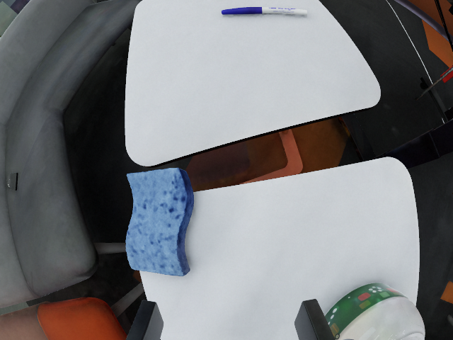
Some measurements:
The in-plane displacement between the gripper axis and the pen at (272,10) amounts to 0.071 m to the right and 0.282 m up.
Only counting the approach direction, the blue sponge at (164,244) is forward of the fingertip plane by 0.093 m.
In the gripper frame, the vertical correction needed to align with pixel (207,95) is 0.127 m up.
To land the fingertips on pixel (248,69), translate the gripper 0.027 m to the right, 0.163 m up and 0.179 m forward.
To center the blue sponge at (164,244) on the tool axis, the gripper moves 0.064 m to the left and 0.024 m down.
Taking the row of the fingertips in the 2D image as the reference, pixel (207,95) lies above it.
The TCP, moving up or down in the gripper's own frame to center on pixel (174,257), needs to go 0.035 m down.
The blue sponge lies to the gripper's left.
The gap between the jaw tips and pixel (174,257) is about 0.107 m.
